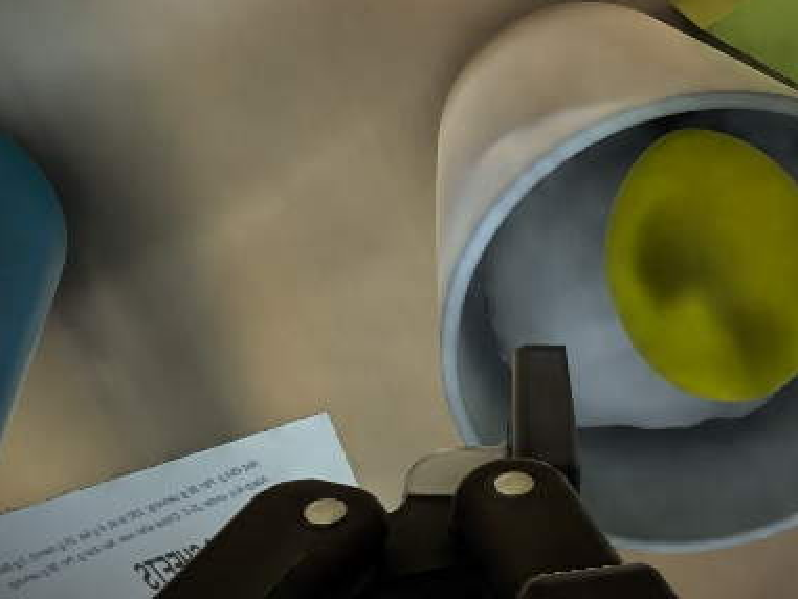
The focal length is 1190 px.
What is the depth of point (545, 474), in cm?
12.0
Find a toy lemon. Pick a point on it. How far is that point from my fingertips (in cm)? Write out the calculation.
Where the fingertips would meet: at (711, 403), depth ≈ 16.7 cm
Toy lemon: at (681, 235), depth ≈ 19.0 cm
Ahead = object depth - fingertip depth = 19.0 - 16.7 = 2.3 cm
Right of the fingertips ≈ -0.1 cm
Down from the fingertips ≈ -2.4 cm
Total distance = √(ahead² + right² + down²) = √(2.3² + (-0.1)² + (-2.4)²) = 3.3 cm
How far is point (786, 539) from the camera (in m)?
0.38
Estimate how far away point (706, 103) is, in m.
0.19
